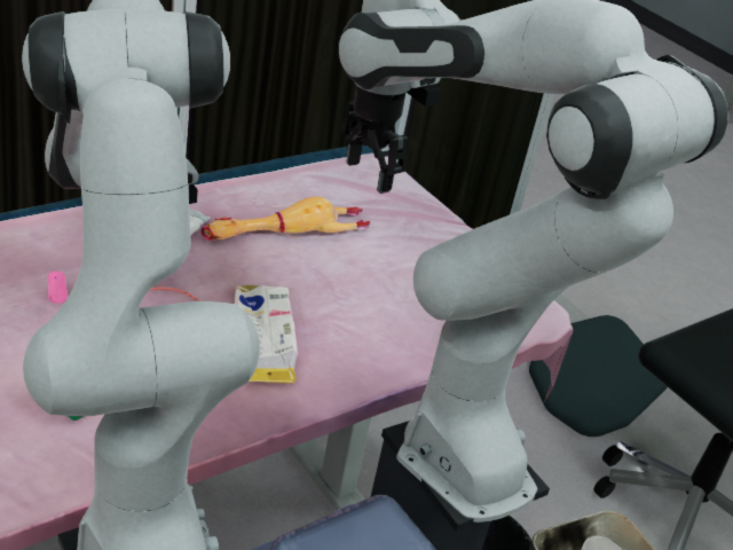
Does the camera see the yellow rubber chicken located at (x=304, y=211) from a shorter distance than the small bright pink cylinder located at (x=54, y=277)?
no
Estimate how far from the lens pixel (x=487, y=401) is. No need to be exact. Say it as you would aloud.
five feet
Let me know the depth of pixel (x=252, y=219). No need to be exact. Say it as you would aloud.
six feet
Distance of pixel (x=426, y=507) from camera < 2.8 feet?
no
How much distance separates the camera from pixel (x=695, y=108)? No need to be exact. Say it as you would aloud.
four feet
